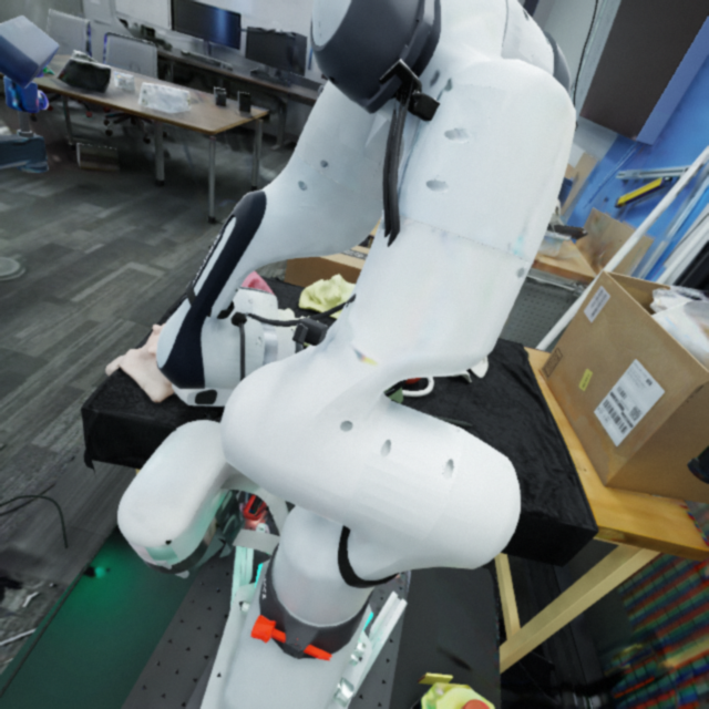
1. I'm trying to figure out how much farther back the surface at (550, 336) is than the surface at (214, 425). Any idea?
117.8 cm.
2. I'm trying to figure out how much farther back the surface at (594, 318) is than the surface at (266, 204). Any idea?
58.0 cm.
3. Tell me how far it is between the surface at (266, 204) and the surface at (155, 429).
51.1 cm.
4. Which one is closer up, the surface at (634, 700) or the surface at (629, 437)?
The surface at (629, 437).
